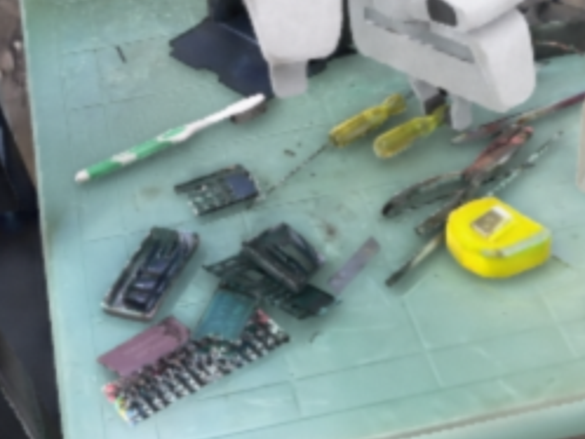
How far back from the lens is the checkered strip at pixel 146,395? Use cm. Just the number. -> 92.3
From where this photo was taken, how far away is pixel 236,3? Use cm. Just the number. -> 130.3
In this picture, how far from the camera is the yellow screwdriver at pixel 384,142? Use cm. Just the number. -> 109.6
